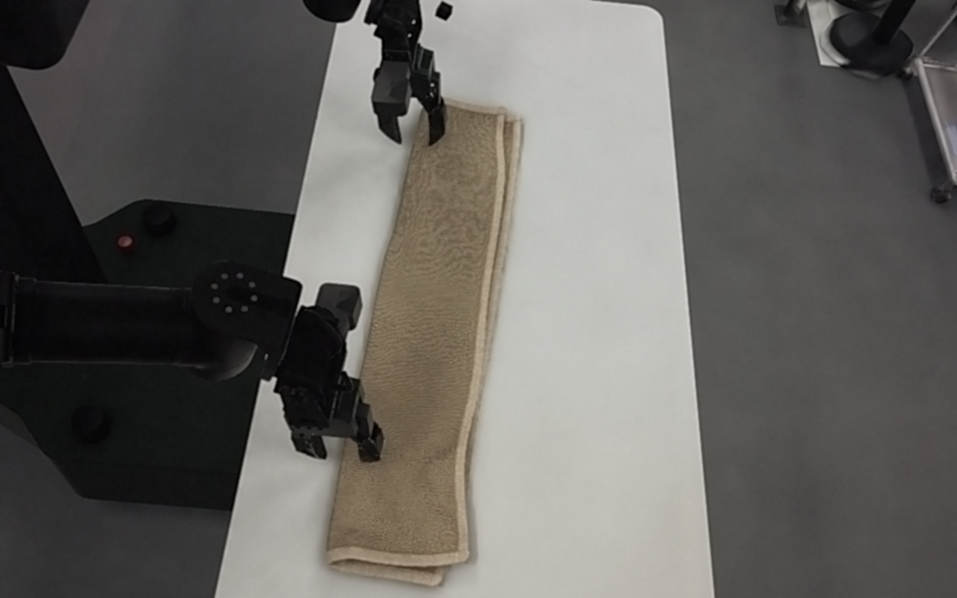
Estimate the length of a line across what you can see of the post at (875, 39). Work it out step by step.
Real span ≈ 31.2 cm
Endpoints: (819, 39), (911, 39)
Span in the image = 911 - 819 = 92 px
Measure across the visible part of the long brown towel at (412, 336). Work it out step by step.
Real span ≈ 17.0 cm
Endpoints: (369, 330), (489, 349)
Span in the image = √((489 - 369)² + (349 - 330)²) = 121 px
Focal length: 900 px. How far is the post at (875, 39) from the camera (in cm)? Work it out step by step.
Distance from the camera = focal length × real span / span in the image = 900 × 31.2 / 92 = 305.2 cm
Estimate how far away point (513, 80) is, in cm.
156.4
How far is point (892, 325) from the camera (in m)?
2.334
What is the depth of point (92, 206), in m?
2.302
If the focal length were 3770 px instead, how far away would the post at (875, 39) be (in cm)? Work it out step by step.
Distance from the camera = focal length × real span / span in the image = 3770 × 31.2 / 92 = 1278.5 cm
